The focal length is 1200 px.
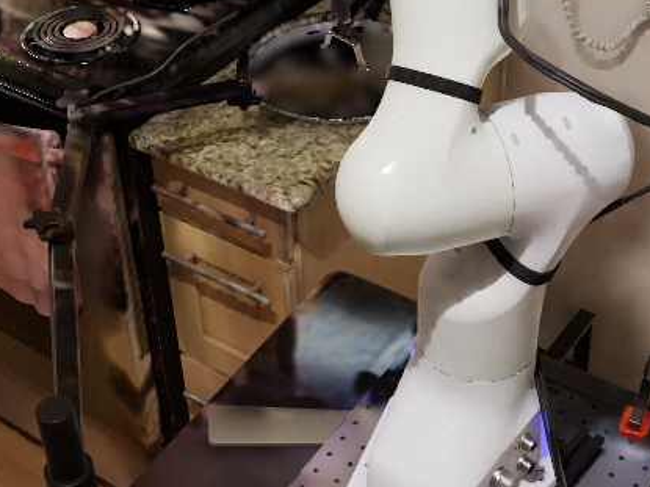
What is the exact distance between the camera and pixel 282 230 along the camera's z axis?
5.284 feet

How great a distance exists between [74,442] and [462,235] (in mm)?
380

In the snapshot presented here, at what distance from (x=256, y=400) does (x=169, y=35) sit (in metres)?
0.654

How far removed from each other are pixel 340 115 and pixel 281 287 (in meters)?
0.253

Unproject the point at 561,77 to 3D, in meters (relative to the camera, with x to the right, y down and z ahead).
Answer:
(0.169, -0.118, 0.857)

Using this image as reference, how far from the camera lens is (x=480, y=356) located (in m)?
1.070

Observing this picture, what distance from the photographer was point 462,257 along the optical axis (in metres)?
1.063

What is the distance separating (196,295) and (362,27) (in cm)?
48.1

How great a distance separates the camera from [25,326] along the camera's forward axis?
2020 mm

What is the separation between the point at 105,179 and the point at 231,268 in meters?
0.220

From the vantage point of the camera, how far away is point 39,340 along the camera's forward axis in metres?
2.016

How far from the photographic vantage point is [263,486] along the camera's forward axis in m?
1.250

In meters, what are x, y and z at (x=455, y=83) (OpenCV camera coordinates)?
(0.101, -0.124, 0.931)

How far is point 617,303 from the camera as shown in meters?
2.143

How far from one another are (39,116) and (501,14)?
95.8 centimetres

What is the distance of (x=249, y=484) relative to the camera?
125.2cm

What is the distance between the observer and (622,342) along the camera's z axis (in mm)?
2188

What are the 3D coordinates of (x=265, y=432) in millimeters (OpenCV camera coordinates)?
(-64, 201, 1295)
